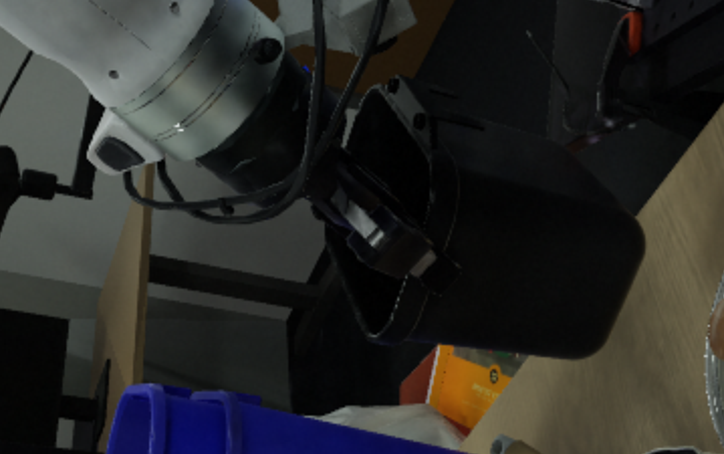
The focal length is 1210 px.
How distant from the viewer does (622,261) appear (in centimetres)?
75.1

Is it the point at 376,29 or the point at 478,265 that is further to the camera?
the point at 478,265

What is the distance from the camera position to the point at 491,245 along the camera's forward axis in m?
0.720

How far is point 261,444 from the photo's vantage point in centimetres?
83.7

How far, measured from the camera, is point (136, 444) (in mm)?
985

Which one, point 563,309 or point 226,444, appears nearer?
point 563,309

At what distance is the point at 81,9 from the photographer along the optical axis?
548 millimetres

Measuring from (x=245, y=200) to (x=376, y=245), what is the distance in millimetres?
77

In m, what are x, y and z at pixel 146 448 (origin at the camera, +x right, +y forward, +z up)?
(-0.176, 0.987, -0.181)

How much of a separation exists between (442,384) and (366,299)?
86.3 cm

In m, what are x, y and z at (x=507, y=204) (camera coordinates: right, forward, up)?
(0.087, 0.721, 0.013)

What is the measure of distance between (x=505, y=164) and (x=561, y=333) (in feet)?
0.371

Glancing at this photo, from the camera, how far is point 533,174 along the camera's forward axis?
2.515 ft

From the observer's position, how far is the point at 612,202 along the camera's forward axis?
0.772m

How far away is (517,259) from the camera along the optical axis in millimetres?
729

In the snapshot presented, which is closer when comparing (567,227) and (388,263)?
(388,263)

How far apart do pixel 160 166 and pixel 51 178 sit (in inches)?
23.88
